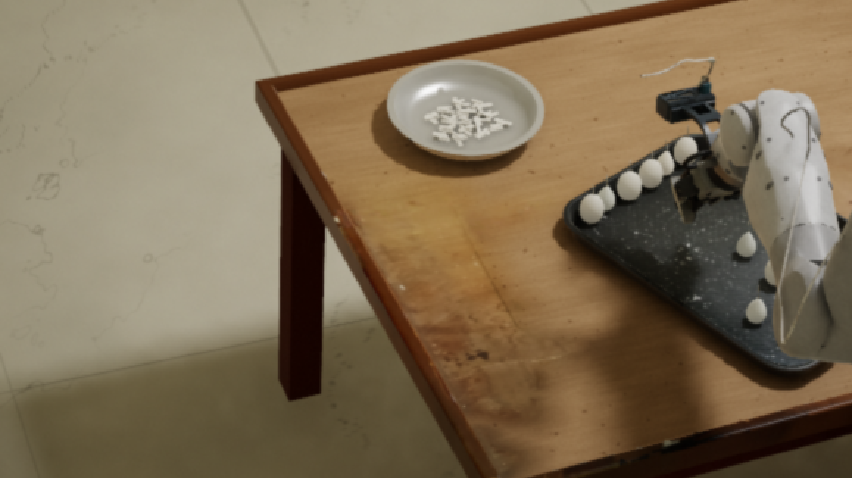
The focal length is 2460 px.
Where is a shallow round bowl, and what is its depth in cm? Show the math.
Position in the image: (455, 81)
Edges: (387, 110), (544, 110)
Size in pixels = 544 - 387 = 157 px
Real size ≈ 21.0 cm
Distance from the camera = focal length * real size / size in pixels = 2460 * 21.0 / 157 = 329.0 cm
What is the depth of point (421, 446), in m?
3.58
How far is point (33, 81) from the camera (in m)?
4.21
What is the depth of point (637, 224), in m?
3.16
